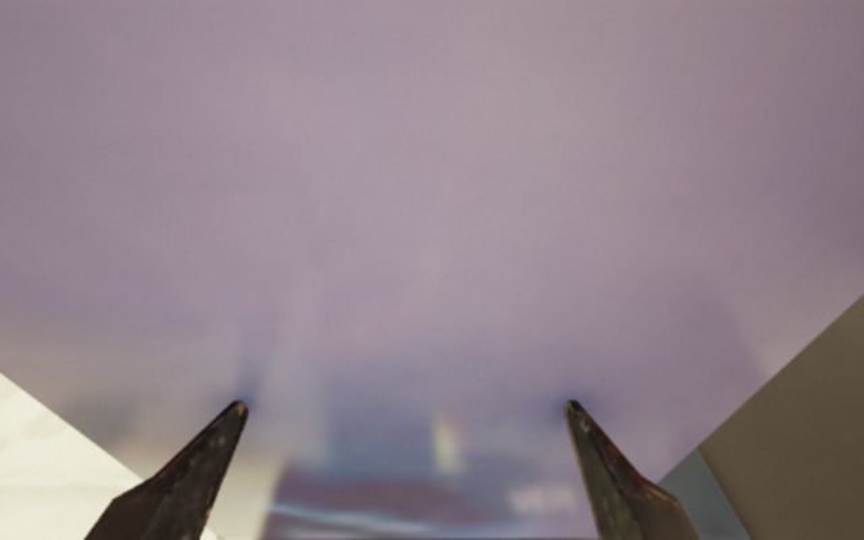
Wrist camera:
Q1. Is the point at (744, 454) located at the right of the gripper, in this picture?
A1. yep

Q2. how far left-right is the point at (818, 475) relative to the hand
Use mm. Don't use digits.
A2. right: three hundred three millimetres

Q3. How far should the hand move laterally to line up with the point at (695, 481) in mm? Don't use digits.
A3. right: one hundred ninety-nine millimetres

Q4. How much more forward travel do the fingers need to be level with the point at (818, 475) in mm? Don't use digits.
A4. seventy millimetres

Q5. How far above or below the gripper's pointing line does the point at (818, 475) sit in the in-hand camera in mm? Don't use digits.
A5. down: one hundred eighty millimetres

